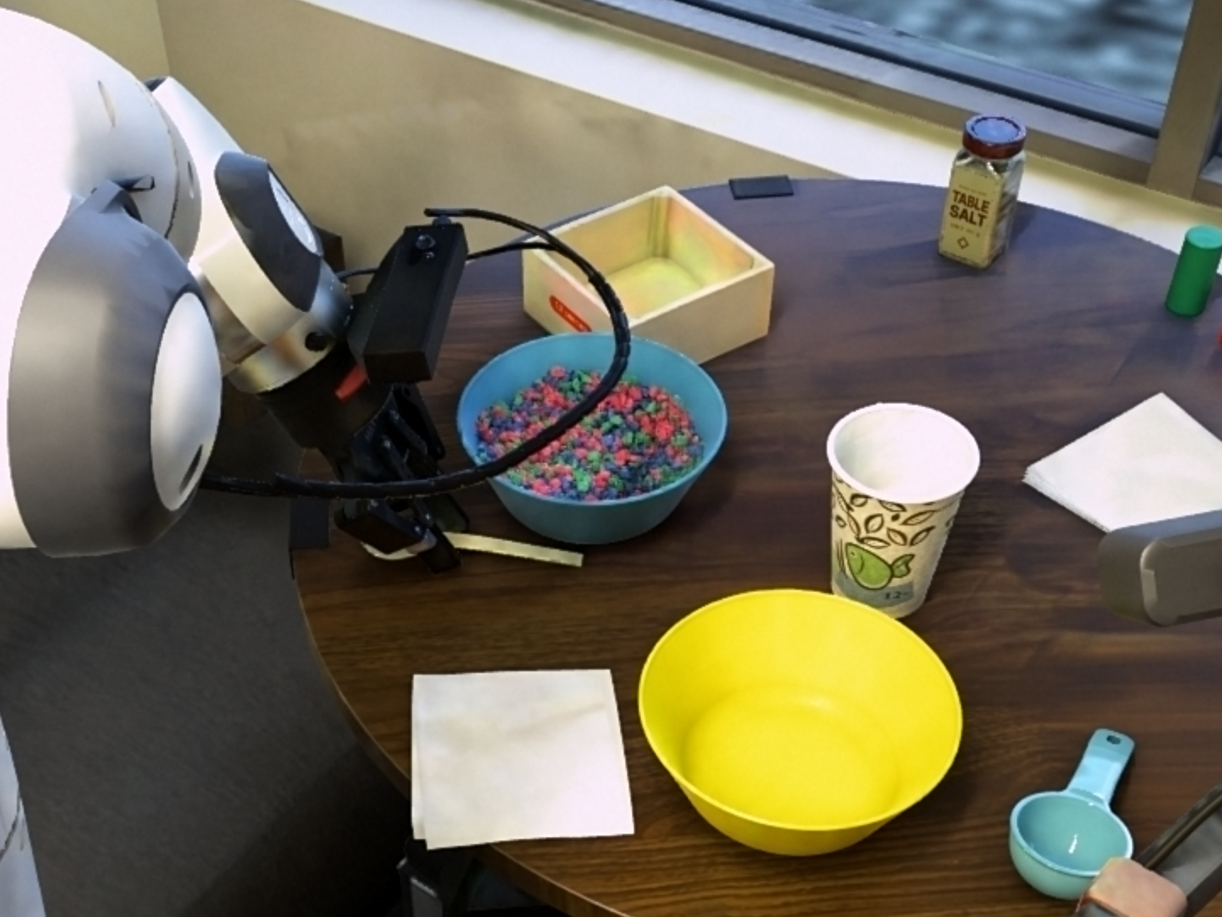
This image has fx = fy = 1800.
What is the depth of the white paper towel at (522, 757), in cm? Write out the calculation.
Real size: about 12.4 cm
Edge pixels: (411, 762), (623, 753)
Apparent size = sqrt((623 - 411)^2 + (762 - 753)^2) = 212 px
Distance from the camera = focal length * real size / apparent size = 1800 * 12.4 / 212 = 105.3 cm
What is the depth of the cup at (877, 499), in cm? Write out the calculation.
Real size: about 7.5 cm
Edge pixels: (832, 480), (949, 529)
Apparent size = sqrt((949 - 832)^2 + (529 - 480)^2) = 127 px
Distance from the camera = focal length * real size / apparent size = 1800 * 7.5 / 127 = 106.3 cm
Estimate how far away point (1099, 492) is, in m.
1.190
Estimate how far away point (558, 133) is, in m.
2.055
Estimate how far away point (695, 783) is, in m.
1.031
